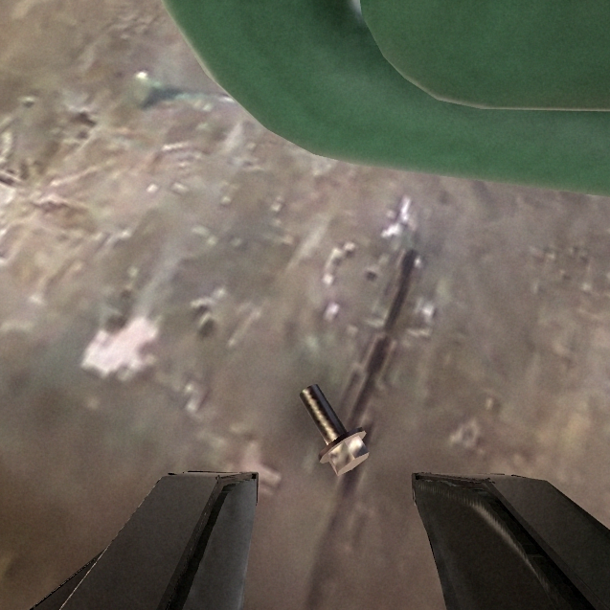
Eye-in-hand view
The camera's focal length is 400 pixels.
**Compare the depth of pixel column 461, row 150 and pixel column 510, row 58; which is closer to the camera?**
pixel column 510, row 58

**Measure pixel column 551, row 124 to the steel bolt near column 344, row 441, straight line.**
~3.1 inches

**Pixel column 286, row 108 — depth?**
~2.9 inches

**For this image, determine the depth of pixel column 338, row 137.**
~3.2 inches

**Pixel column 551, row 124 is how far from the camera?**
~3.3 inches

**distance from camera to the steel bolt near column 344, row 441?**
~3.3 inches

